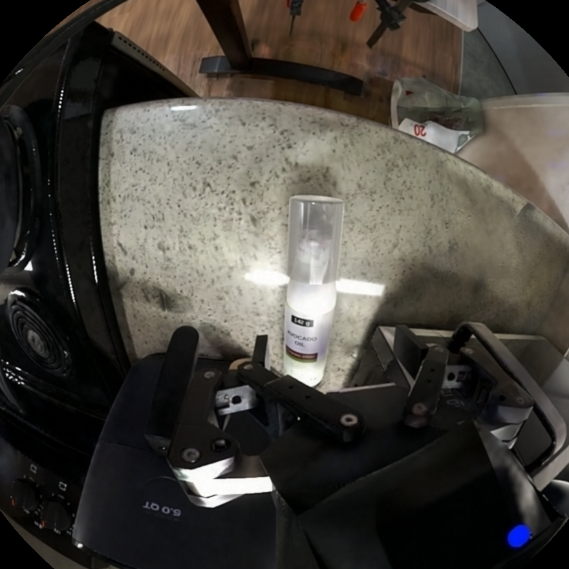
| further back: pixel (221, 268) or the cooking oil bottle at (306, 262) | pixel (221, 268) |
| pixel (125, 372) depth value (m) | 0.331 |
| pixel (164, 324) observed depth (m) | 0.305 |
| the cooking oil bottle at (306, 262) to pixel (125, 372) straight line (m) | 0.346 |
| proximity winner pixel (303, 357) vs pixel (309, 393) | pixel (309, 393) |
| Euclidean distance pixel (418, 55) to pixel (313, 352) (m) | 1.421 |
